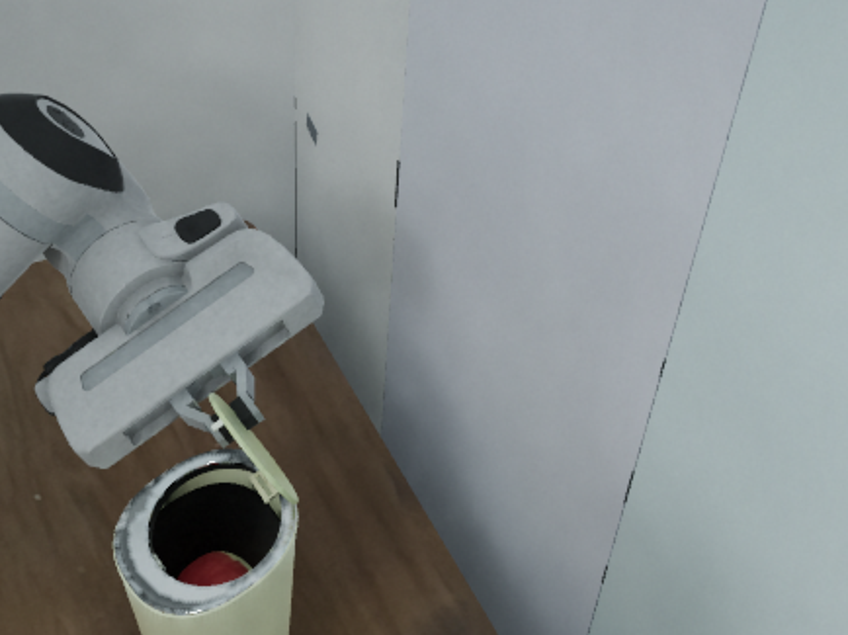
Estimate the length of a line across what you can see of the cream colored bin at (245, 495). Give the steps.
Physical span ~ 12.6 cm
Edge pixels: (113, 547), (293, 561)
Span in pixels = sqrt((293 - 113)**2 + (561 - 547)**2) = 181 px
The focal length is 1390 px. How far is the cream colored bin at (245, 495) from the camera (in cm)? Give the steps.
Distance = focal length * physical span / span in pixels = 1390 * 12.6 / 181 = 96.8 cm
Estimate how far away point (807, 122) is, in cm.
67.6
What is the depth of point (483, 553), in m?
1.26
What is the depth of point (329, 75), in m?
1.27
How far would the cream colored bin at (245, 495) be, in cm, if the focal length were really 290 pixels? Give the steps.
Distance = focal length * physical span / span in pixels = 290 * 12.6 / 181 = 20.2 cm
